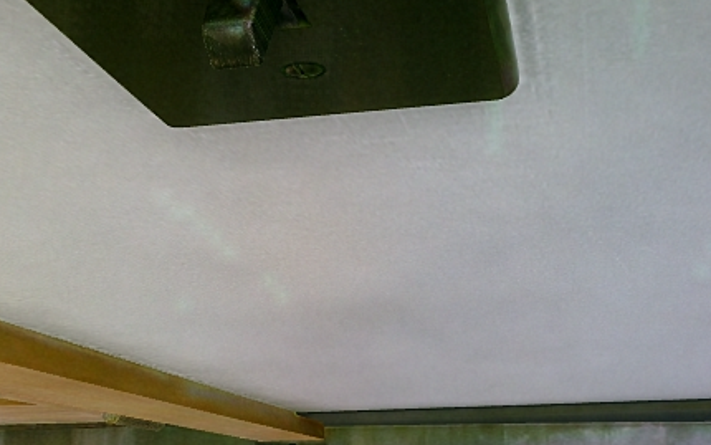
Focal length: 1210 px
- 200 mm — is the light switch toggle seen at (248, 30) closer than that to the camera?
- yes
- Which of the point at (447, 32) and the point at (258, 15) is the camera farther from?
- the point at (447, 32)
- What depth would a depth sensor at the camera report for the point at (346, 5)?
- about 178 mm
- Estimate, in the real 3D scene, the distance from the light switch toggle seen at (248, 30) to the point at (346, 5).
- about 24 mm
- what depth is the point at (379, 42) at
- about 192 mm
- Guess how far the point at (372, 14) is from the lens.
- about 182 mm
